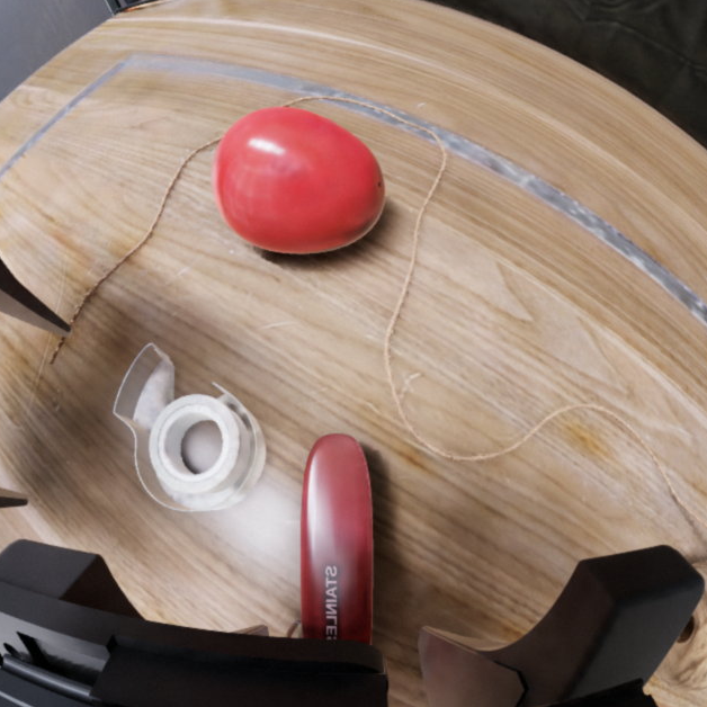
Teleop here — fingers closer to the red rounded toy or the red swiss knife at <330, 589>?
Of the red rounded toy and the red swiss knife, the fingers are closer to the red swiss knife.
Teleop here — fingers closer to the tape roll at <148, 402> or the surface at <420, 189>?
Of the tape roll at <148, 402> and the surface at <420, 189>, the fingers are closer to the tape roll at <148, 402>.
Teleop here — fingers closer to the surface at <569, 157> or the surface at <552, 545>?
Of the surface at <569, 157> and the surface at <552, 545>, the fingers are closer to the surface at <552, 545>.
